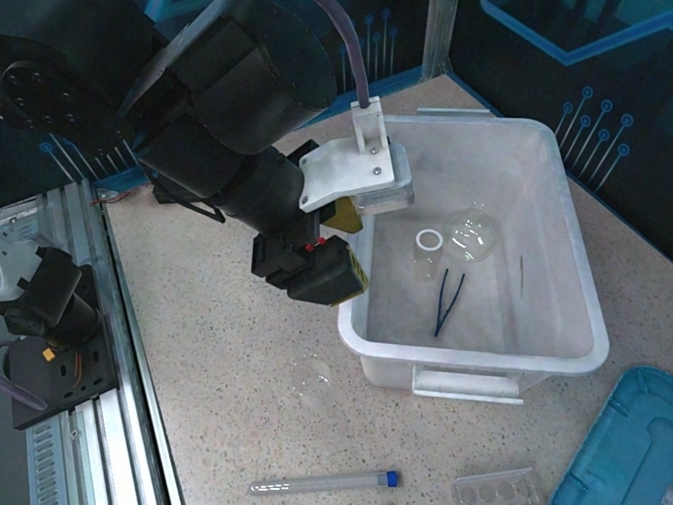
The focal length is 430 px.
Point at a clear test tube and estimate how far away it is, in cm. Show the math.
Pixel: (359, 480)
Edge pixels: (247, 489), (387, 479)
Size in the image = √((387 - 247)² + (489 - 479)²) = 140 px
Real size ≈ 15.0 cm
Distance = focal length · real size / size in the image = 430 · 15.0 / 140 = 46.1 cm
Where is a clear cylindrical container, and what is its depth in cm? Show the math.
Pixel: (421, 254)
Edge pixels: (410, 253), (441, 258)
Size in the image = √((441 - 410)² + (258 - 253)²) = 31 px
Real size ≈ 4.1 cm
Distance = focal length · real size / size in the image = 430 · 4.1 / 31 = 56.9 cm
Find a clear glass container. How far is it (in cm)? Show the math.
Pixel: (479, 234)
Edge pixels: (456, 210), (481, 260)
Size in the image = √((481 - 456)² + (260 - 210)²) = 56 px
Real size ≈ 7.9 cm
Distance = focal length · real size / size in the image = 430 · 7.9 / 56 = 60.7 cm
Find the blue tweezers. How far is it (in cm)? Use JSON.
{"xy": [443, 319], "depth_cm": 56.1}
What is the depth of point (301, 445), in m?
0.497
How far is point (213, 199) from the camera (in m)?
0.303
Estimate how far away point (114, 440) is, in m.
0.511
